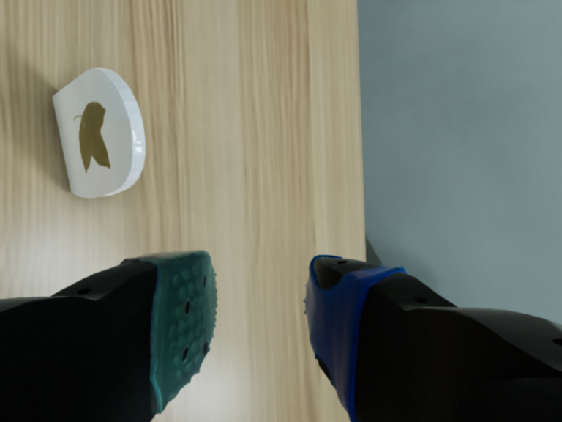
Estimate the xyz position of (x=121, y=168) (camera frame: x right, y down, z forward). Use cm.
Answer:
(-7.3, -2.0, 19.2)

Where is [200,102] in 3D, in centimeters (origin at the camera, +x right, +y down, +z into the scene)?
(-5.9, -7.9, 30.4)

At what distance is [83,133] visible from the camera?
0.711 feet

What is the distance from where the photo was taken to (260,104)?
341 millimetres

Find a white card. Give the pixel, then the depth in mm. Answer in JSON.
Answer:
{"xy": [94, 120], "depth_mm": 203}

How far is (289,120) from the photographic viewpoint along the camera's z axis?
0.36 meters

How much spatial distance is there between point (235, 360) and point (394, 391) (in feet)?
0.90

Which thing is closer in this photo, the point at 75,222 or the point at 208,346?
the point at 208,346

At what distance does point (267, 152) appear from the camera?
0.34 metres

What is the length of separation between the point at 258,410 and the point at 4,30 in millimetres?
307

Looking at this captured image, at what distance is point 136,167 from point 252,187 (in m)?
0.15

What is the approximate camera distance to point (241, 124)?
0.33m

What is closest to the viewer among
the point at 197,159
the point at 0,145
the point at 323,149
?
the point at 0,145

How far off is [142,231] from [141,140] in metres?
0.11

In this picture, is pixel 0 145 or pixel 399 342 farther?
pixel 0 145

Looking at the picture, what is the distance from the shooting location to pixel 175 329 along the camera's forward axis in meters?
0.08

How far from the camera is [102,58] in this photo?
25.9 cm

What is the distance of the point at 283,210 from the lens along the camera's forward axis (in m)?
0.36
